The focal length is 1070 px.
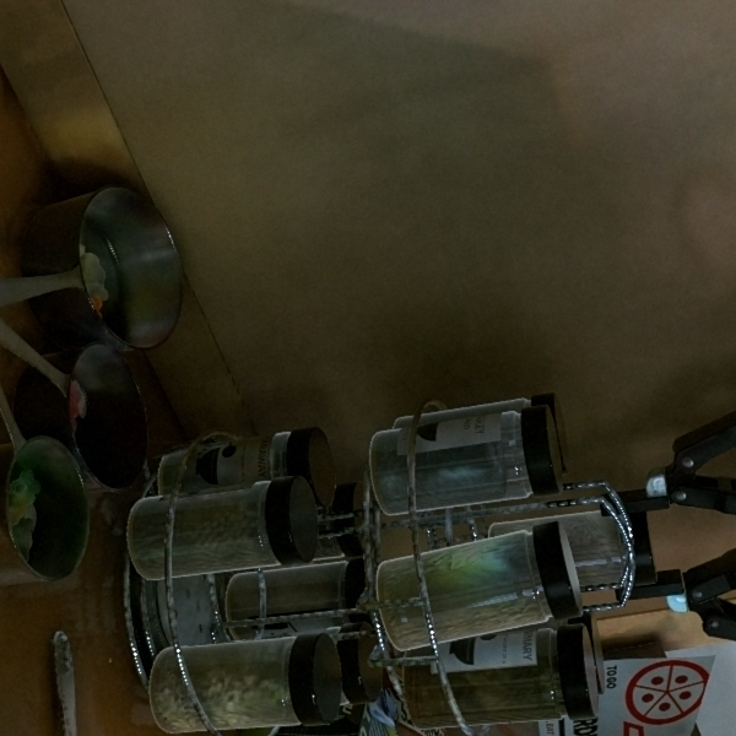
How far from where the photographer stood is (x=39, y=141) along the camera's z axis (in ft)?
1.810

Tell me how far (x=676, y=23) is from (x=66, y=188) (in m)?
0.318

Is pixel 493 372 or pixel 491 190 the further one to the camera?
pixel 493 372

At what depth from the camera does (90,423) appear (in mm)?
556

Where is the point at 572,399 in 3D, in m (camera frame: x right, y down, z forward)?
(0.121, 0.019, 0.631)

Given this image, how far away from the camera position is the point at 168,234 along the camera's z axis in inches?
22.46

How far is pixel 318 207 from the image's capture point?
567 mm

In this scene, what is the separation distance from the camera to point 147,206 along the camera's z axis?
1.836 ft

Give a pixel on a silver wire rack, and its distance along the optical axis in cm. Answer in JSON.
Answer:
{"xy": [201, 610], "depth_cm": 62.4}

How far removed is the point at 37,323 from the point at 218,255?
0.108 m

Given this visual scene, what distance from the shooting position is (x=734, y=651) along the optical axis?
94.1 cm

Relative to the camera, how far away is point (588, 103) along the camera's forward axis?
52.6cm

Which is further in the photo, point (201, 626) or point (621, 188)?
point (201, 626)

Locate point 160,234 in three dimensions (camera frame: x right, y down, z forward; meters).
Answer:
(-0.111, -0.071, 0.572)

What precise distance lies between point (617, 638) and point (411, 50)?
1.447 feet

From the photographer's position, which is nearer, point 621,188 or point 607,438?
point 621,188

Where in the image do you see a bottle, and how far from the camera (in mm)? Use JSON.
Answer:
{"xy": [445, 470], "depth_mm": 517}

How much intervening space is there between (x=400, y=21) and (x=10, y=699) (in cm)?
35.4

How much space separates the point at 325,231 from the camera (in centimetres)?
57.5
